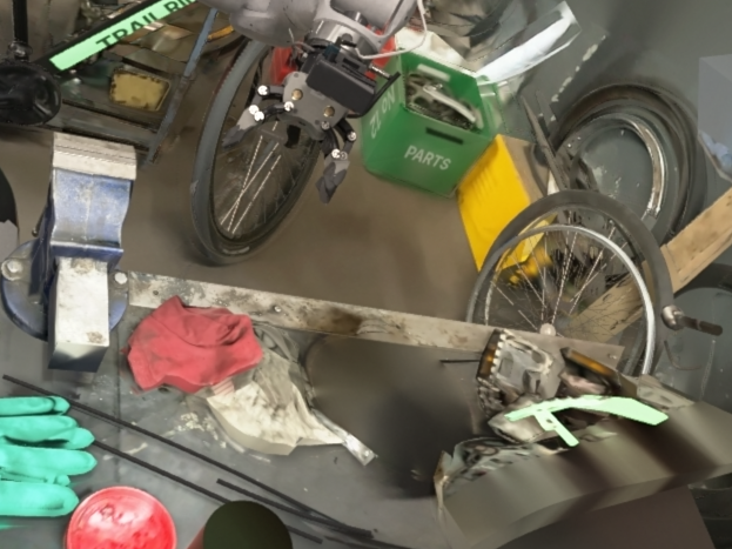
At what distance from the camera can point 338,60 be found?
92.2 centimetres

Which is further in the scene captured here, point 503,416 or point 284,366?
point 503,416

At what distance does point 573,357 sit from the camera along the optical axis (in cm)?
140.8

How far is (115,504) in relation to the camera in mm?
977

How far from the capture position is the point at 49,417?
98.4 centimetres

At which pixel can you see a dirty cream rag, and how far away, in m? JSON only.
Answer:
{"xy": [270, 422], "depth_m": 1.088}

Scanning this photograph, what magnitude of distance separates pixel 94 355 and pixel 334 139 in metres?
0.34

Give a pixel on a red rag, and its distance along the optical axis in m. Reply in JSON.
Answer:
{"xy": [167, 333], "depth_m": 1.110}

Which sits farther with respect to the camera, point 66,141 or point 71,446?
point 66,141

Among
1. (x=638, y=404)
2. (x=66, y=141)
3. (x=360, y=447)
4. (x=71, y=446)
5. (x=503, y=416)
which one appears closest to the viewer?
(x=71, y=446)

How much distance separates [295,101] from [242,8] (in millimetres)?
351

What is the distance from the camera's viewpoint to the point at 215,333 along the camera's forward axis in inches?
43.70

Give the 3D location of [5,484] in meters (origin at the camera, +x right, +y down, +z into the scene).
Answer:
(-0.350, 0.203, 0.916)

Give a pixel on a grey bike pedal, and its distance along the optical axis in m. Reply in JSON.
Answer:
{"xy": [491, 365], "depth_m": 1.344}

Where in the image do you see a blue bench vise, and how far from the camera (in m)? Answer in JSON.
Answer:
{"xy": [92, 207], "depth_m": 1.045}

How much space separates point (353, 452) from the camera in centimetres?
115.1

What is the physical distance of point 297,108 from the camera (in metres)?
0.99

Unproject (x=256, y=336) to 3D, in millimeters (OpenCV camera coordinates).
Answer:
(-133, 75, 1144)

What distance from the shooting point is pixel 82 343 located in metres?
0.97

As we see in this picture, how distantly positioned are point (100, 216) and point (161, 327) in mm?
153

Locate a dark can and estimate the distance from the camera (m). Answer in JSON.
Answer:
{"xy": [236, 536], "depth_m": 0.894}
